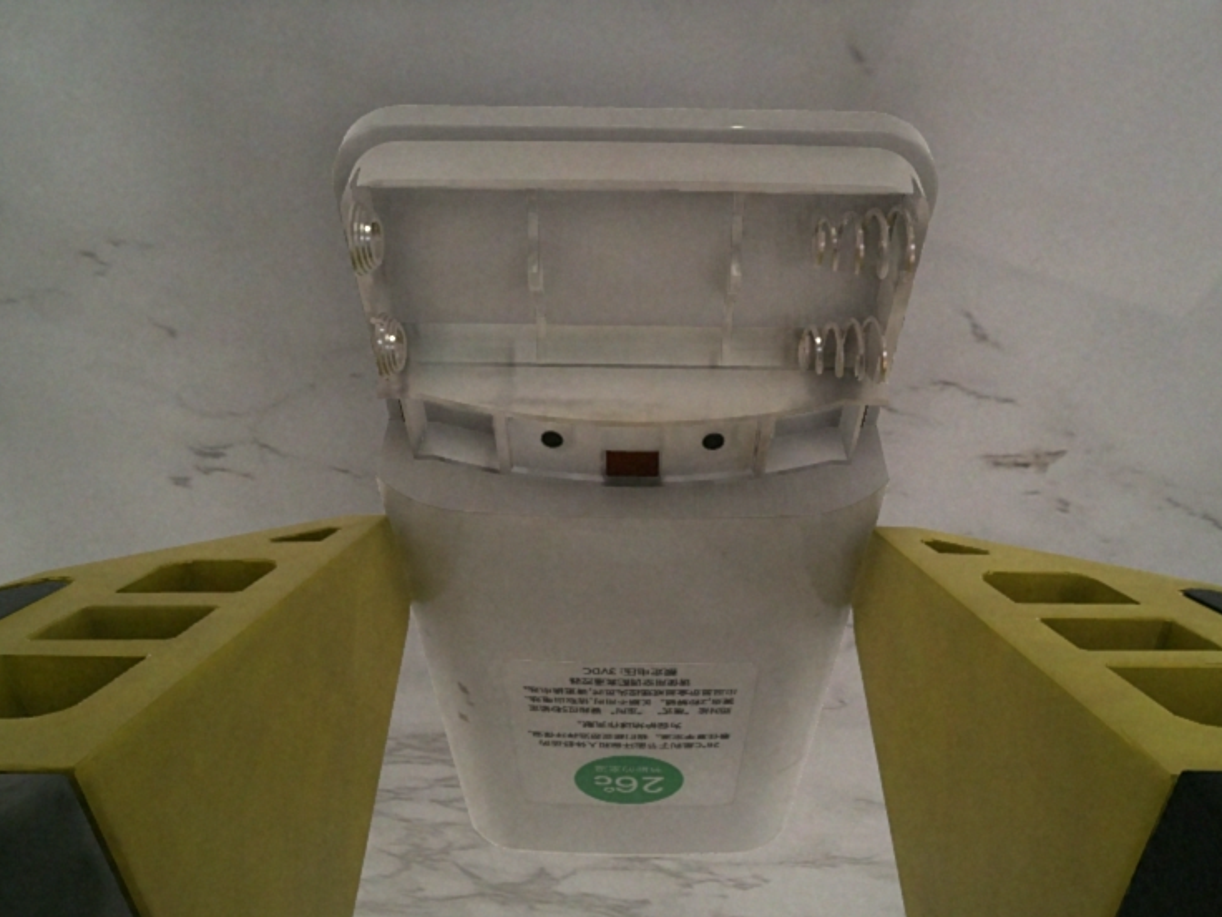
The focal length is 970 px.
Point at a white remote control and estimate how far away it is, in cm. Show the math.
Location: (562, 484)
Edge pixels: (377, 478), (888, 484)
Apparent span = √((888 - 377)² + (484 - 478)²) = 511 px
Actual span ≈ 5.3 cm
Depth = focal length · actual span / apparent span = 970 · 5.3 / 511 = 10.1 cm
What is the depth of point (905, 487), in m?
0.187
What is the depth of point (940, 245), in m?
0.149
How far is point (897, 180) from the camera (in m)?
0.080
